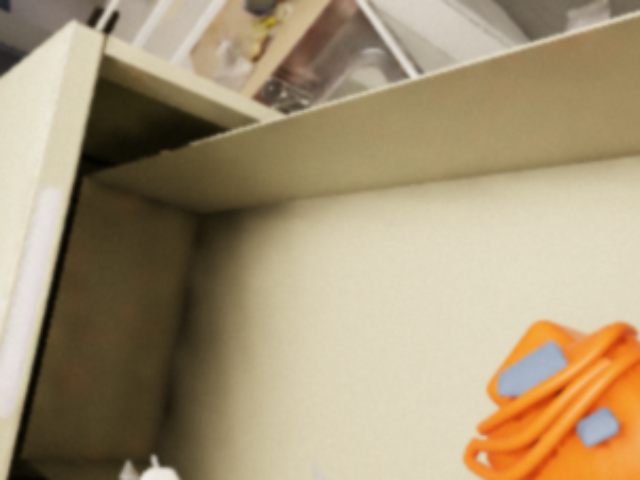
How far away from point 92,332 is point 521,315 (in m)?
0.461

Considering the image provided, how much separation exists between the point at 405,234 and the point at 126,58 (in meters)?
0.284

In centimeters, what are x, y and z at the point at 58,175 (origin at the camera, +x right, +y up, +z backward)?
(-17.3, 4.3, -40.0)

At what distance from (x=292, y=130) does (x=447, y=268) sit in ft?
0.559

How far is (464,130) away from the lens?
0.456 meters

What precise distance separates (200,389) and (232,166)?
0.927 feet

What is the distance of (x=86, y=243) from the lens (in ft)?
2.342

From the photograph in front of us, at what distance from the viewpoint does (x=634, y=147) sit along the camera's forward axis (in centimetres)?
45.5

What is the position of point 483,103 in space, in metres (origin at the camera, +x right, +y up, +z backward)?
(0.094, 0.084, -0.410)

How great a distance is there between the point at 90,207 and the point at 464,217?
41.7 cm

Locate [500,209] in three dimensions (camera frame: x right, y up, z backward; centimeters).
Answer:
(13.2, 2.6, -52.9)

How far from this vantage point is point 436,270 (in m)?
0.556

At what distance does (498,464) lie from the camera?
34.7cm

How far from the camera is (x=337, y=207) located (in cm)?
65.5

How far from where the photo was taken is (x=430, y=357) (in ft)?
1.773

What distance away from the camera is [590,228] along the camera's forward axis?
479mm

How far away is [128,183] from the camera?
72.3 cm
